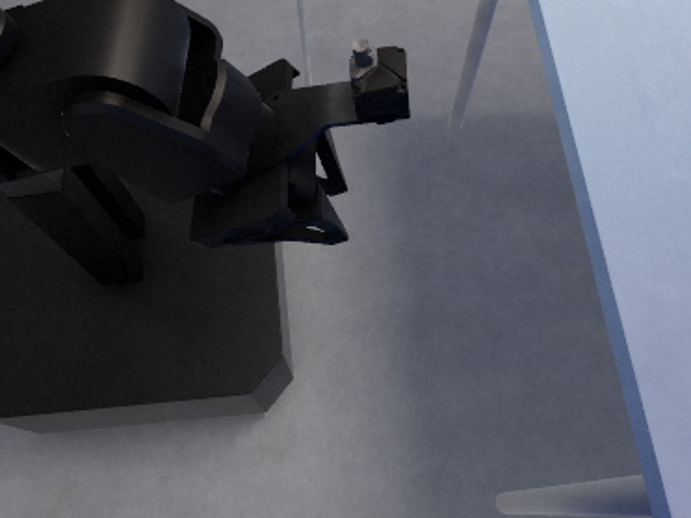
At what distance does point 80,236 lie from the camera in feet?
2.827

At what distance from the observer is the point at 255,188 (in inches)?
11.23

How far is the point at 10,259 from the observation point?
3.529 feet

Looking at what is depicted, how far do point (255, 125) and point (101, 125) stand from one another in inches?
2.94

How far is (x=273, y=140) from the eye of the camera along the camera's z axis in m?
0.285

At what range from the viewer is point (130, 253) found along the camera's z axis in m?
1.006

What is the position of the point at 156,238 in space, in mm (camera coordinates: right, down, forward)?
(-391, -47, 1095)

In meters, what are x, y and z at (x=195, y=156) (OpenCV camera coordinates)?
(-0.070, -0.048, 0.245)

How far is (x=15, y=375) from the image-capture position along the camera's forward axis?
98.7 cm

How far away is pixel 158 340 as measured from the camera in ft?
3.332

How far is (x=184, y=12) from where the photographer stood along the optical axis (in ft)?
0.831

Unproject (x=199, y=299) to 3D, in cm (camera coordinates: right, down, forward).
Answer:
(-28.6, 7.1, 104.6)

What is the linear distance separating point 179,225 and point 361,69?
3.047 feet

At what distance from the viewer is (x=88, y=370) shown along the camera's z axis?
993 mm
